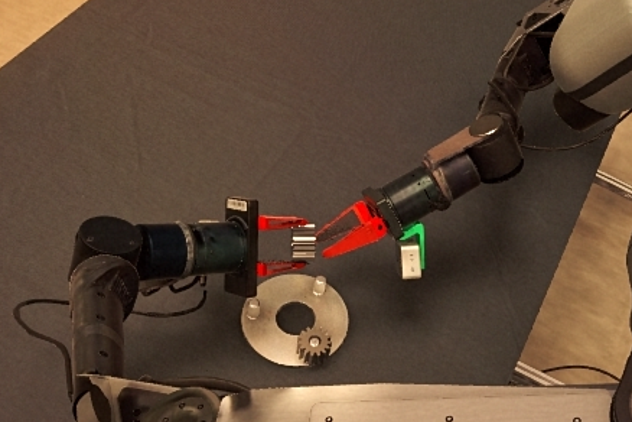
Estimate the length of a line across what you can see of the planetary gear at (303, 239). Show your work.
True span ≈ 4.1 cm
Endpoints: (303, 225), (303, 261)
Apparent span = 261 − 225 = 36 px
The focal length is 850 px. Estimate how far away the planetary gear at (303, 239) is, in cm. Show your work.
Depth = focal length × true span ÷ apparent span = 850 × 4.1 ÷ 36 = 96.8 cm
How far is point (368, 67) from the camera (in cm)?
144.8
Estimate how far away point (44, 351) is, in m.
1.02
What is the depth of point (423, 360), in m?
1.10
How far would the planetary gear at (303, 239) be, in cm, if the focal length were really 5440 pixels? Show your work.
Depth = focal length × true span ÷ apparent span = 5440 × 4.1 ÷ 36 = 619.6 cm
